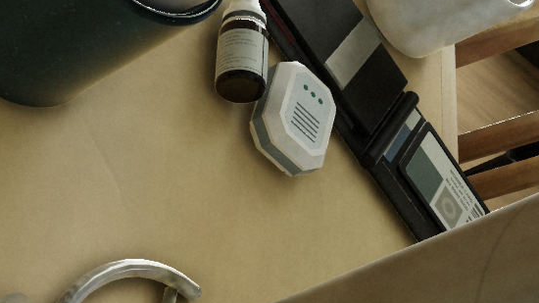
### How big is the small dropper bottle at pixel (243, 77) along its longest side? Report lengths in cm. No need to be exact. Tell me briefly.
It comes to about 4 cm.

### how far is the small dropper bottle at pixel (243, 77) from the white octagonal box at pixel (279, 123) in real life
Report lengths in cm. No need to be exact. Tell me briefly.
Around 3 cm.

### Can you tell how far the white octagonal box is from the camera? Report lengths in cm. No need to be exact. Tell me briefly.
It's about 66 cm away.

